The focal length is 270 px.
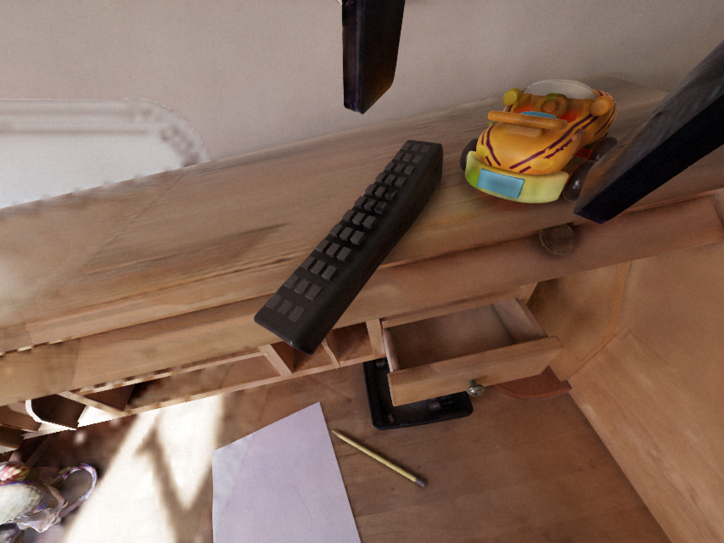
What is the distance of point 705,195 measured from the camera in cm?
26.1

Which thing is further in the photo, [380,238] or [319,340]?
[380,238]

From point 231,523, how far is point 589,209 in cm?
61.8

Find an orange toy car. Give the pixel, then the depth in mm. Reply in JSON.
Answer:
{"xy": [555, 133], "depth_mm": 189}

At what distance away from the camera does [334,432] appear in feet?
1.652

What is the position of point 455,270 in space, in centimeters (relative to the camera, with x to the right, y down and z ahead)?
(8.4, -0.1, 25.1)

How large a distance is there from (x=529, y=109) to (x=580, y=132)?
2.14 inches

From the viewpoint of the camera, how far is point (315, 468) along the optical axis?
47.3cm

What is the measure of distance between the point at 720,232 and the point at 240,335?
1.445 ft

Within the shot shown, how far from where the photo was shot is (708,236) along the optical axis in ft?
0.840

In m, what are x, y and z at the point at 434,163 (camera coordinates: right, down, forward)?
(0.062, -0.093, 0.239)

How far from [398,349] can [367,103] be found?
0.384 metres

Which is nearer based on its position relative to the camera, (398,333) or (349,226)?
(349,226)

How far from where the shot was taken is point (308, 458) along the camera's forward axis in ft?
1.588

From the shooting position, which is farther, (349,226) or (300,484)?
(300,484)

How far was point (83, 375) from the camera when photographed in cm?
23.9

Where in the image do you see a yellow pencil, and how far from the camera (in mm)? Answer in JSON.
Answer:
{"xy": [347, 439], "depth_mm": 493}

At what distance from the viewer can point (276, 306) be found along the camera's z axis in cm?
16.0

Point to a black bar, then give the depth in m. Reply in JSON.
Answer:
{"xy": [323, 304], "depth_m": 0.158}

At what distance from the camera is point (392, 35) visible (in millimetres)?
80
